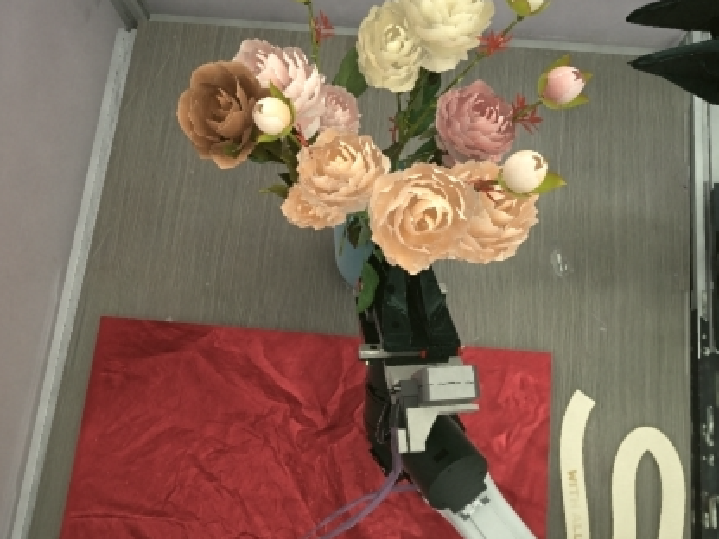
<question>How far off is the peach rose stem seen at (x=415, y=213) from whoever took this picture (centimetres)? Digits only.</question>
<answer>37</answer>
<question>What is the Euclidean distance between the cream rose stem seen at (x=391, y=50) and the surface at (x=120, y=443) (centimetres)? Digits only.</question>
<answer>54</answer>
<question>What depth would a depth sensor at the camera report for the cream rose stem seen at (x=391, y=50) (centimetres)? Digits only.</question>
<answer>46</answer>
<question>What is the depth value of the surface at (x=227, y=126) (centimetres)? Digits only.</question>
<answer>40</answer>
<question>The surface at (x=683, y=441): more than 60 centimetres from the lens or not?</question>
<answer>Yes.</answer>
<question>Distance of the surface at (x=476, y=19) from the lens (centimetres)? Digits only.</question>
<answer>45</answer>
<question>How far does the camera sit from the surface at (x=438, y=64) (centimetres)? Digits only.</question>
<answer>47</answer>
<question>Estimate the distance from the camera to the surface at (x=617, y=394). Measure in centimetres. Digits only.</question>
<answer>75</answer>
